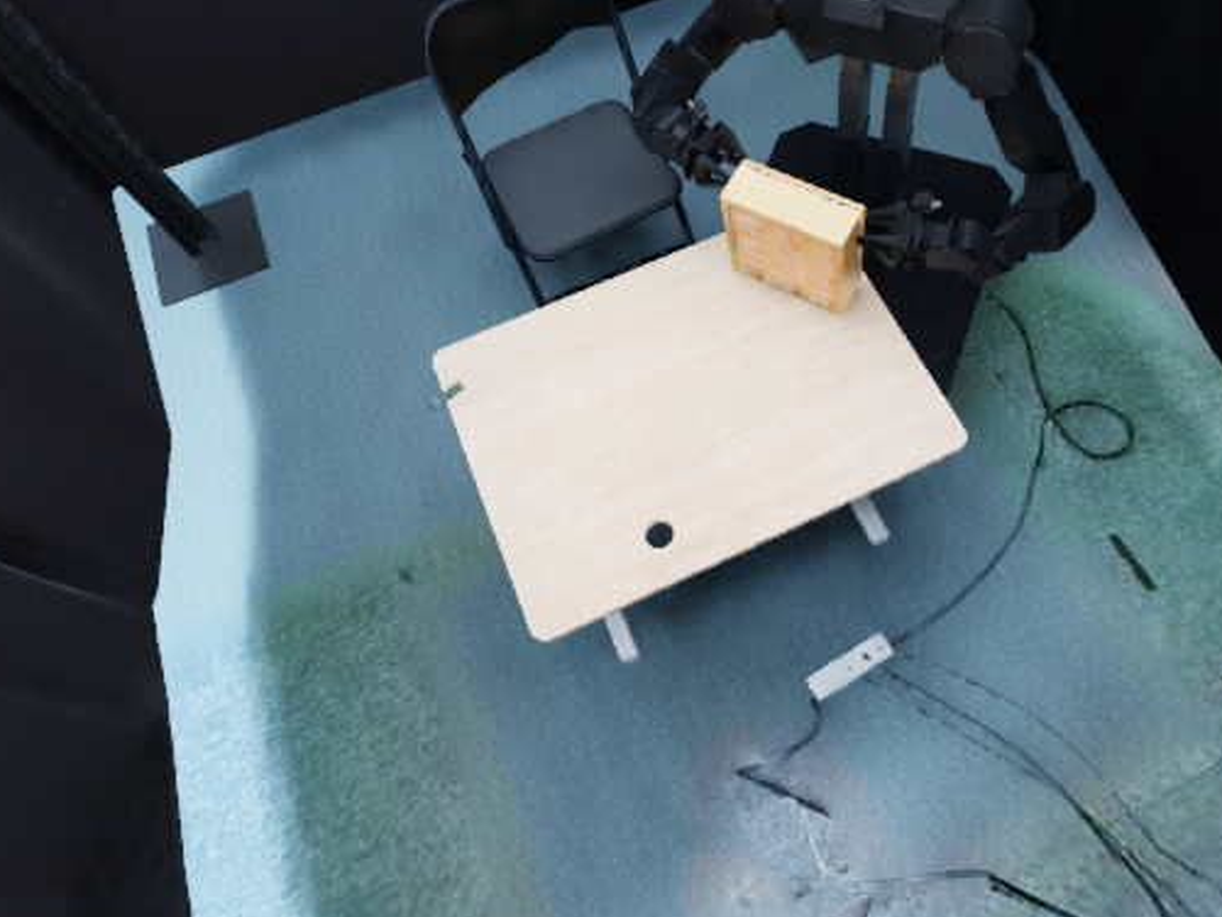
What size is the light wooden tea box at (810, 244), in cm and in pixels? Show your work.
Actual size ≈ 26.7 cm
Endpoints: (721, 208), (862, 265)
Size in the image = sqrt((862 - 721)^2 + (265 - 208)^2) = 152 px
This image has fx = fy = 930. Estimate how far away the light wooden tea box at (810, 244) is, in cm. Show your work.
Distance = focal length * actual size / size in the image = 930 * 26.7 / 152 = 163.4 cm
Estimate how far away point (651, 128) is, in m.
1.637
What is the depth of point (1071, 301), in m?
2.396
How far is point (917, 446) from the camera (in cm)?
158.4
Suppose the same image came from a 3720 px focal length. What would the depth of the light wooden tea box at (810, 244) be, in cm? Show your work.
Distance = focal length * actual size / size in the image = 3720 * 26.7 / 152 = 653.4 cm
